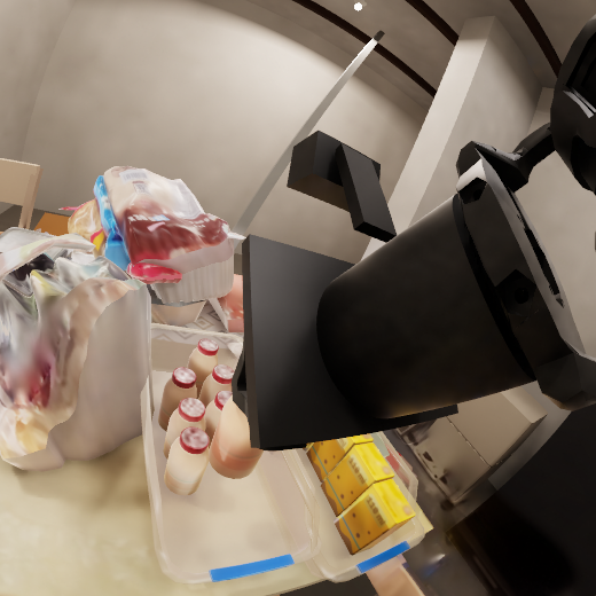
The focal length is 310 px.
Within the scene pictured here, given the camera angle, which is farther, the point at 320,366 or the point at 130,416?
the point at 130,416

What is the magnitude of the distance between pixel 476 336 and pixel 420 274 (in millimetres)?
19

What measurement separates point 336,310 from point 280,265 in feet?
0.079

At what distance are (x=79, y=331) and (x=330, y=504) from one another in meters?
0.314

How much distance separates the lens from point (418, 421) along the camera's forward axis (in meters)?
0.110

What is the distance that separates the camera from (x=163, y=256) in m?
0.373

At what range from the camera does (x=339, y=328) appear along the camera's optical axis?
9.0cm

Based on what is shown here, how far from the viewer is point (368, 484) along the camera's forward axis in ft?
0.891

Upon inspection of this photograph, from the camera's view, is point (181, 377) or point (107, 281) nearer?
point (107, 281)

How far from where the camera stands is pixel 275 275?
9.9 cm

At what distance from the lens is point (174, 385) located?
29.4 centimetres

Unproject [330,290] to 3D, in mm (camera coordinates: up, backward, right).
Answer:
(2, -103, 11)

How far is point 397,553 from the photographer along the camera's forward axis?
228 millimetres

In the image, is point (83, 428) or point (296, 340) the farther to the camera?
point (83, 428)

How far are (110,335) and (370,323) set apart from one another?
0.688 ft

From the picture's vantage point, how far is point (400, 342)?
0.074 meters

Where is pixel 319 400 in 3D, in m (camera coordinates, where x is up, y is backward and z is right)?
(-0.030, -0.089, 0.006)

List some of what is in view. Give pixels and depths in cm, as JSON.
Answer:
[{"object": "yellow drink carton", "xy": [395, 510], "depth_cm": 23.7}]
